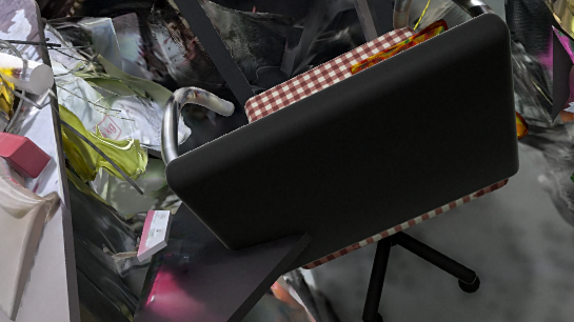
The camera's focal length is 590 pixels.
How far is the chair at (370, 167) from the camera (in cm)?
66.8
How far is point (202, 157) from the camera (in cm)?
61.7
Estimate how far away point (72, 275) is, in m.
0.576
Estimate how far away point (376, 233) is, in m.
0.789
